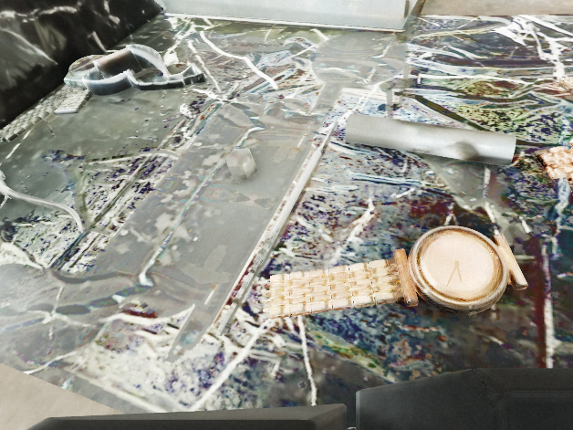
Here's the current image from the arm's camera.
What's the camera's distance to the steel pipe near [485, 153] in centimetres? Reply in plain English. About 17.1 cm.
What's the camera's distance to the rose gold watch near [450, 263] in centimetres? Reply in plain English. About 14.5 cm.
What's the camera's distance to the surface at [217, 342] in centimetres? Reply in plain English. About 15.7 cm.
